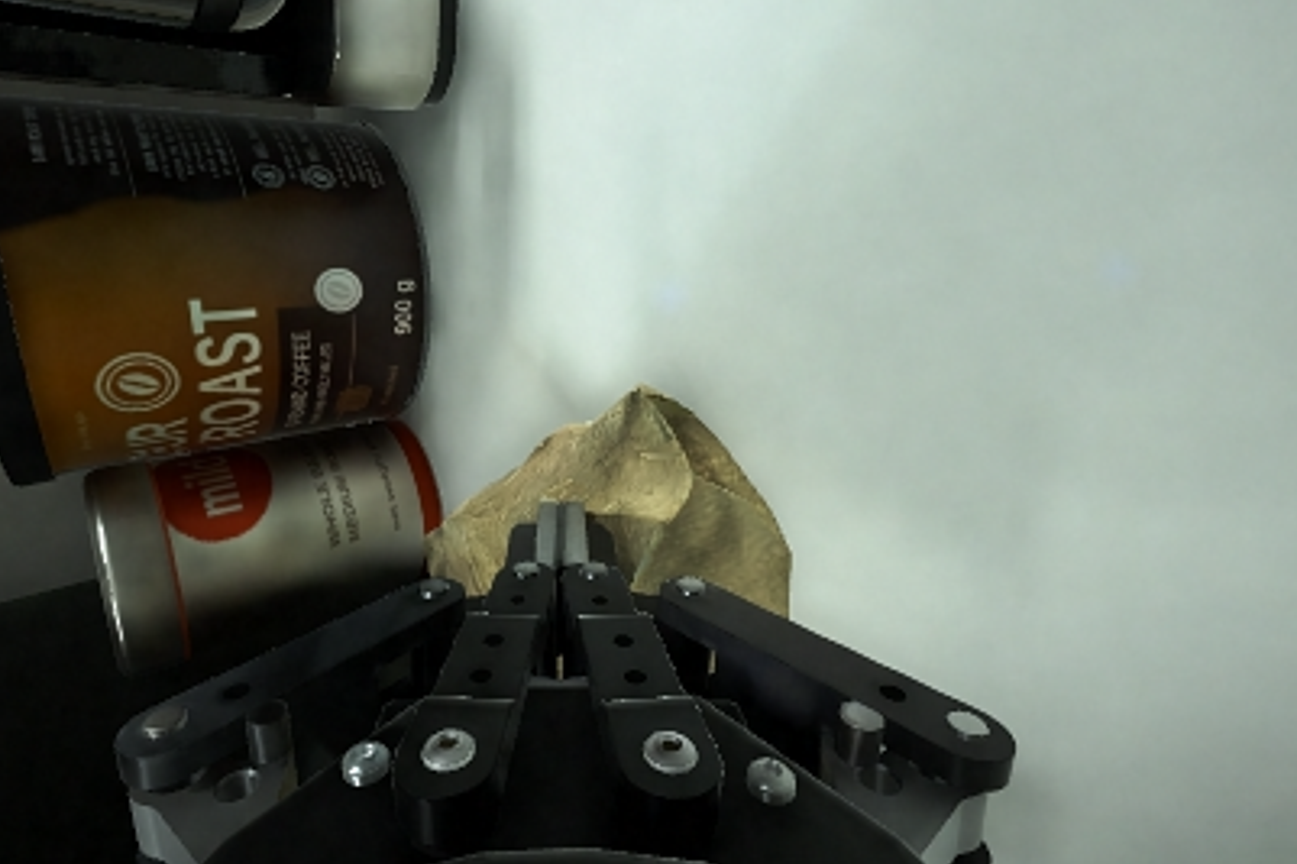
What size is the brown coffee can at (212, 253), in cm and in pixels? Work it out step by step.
Physical size ≈ 14.1 cm
Edge pixels: (187, 110), (245, 443)
Apparent size = √((245 − 187)² + (443 − 110)²) = 338 px
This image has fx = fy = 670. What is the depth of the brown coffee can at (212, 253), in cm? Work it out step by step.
Depth = focal length × physical size / apparent size = 670 × 14.1 / 338 = 27.9 cm
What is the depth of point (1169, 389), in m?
0.11
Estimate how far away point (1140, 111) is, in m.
0.10
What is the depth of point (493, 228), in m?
0.26
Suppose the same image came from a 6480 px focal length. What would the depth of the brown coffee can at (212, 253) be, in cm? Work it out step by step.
Depth = focal length × physical size / apparent size = 6480 × 14.1 / 338 = 270.3 cm
